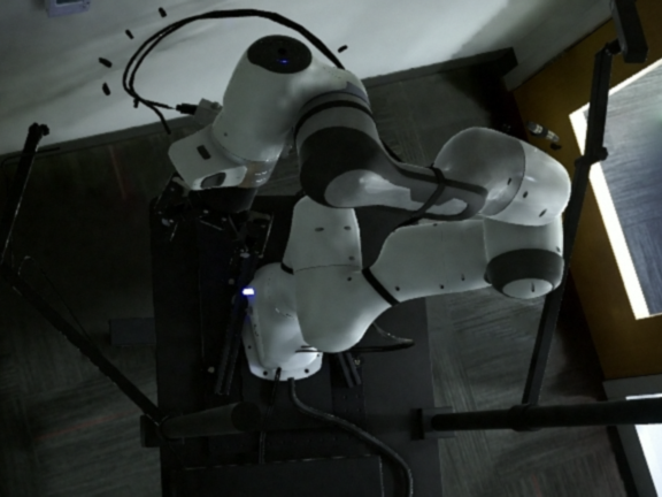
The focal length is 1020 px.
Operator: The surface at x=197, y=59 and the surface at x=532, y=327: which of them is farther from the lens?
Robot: In this photo, of the surface at x=197, y=59 and the surface at x=532, y=327, the more distant one is the surface at x=532, y=327.
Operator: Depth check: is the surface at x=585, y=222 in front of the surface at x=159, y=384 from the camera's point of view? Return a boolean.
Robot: False
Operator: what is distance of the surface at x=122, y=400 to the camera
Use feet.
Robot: Seen from the camera, the surface at x=122, y=400 lies at a depth of 8.9 feet.
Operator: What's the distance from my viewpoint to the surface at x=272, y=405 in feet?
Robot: The scene depth at the surface at x=272, y=405 is 6.2 feet.
